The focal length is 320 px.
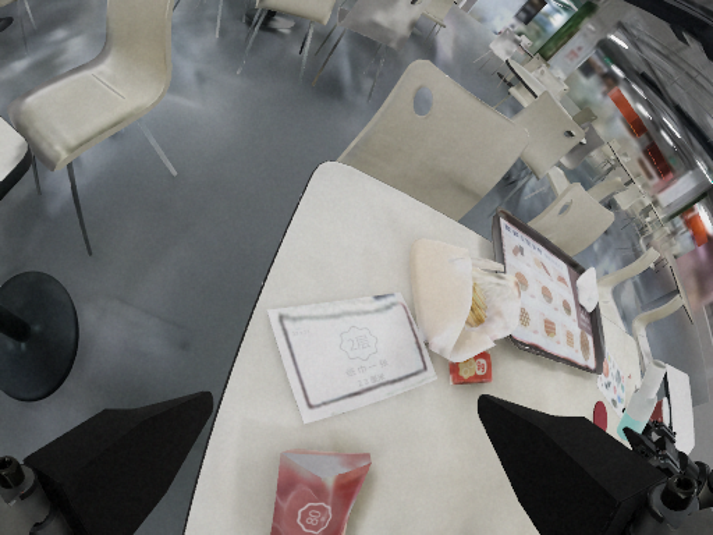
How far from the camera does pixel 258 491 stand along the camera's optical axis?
0.236 metres

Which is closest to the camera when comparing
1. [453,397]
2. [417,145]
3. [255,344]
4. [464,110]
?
[255,344]

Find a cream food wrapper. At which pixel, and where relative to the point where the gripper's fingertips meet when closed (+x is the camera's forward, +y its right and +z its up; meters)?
(437, 276), offset (0.303, 0.107, 0.027)

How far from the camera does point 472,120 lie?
24.51 inches

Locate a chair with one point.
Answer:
(132, 81)

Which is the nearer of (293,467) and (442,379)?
(293,467)

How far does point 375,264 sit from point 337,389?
167 millimetres

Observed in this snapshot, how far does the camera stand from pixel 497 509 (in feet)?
1.071

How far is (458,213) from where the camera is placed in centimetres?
85.0

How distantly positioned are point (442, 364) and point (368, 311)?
0.408ft

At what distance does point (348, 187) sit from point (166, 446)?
1.372 feet

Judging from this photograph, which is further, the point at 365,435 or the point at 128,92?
the point at 128,92

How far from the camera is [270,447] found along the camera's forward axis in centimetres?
26.1

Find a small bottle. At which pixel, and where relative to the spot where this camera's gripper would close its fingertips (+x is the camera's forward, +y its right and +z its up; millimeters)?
(639, 399), offset (143, 325, -110)

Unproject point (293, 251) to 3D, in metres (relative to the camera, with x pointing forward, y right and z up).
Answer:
(0.361, -0.074, 0.019)

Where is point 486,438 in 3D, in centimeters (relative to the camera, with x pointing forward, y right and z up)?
(36.9, 18.2, -23.8)

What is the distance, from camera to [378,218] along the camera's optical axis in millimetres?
441

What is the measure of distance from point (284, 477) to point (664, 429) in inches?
18.35

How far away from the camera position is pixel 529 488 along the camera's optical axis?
0.047m

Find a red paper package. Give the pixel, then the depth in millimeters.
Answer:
(332, 479), 225 millimeters

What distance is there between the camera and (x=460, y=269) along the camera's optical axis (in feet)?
1.235
